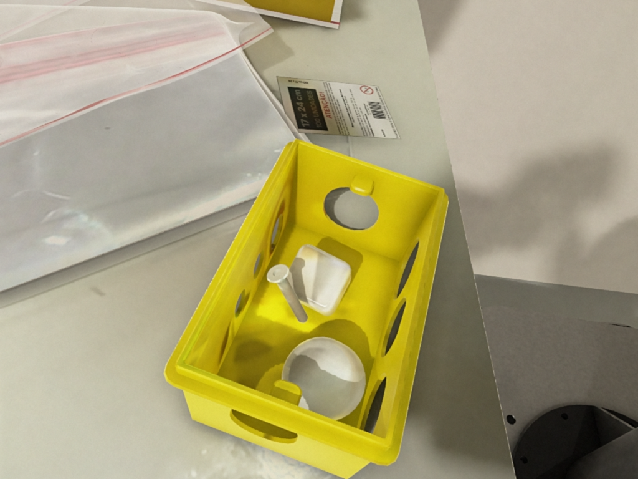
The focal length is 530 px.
the yellow box located at column 217, row 372 camera range: 6.8 inches
proximity winner the label card located at column 342, row 108 vs the point at column 201, row 232: the point at column 201, row 232
3D distance between the label card located at column 342, row 108 and the yellow box located at column 217, row 372: 6.0 inches
range delta the point at column 414, row 39 minus the point at column 352, row 118: 2.5 inches
camera proximity the point at column 482, row 322 vs the point at column 440, row 151: the point at column 482, row 322
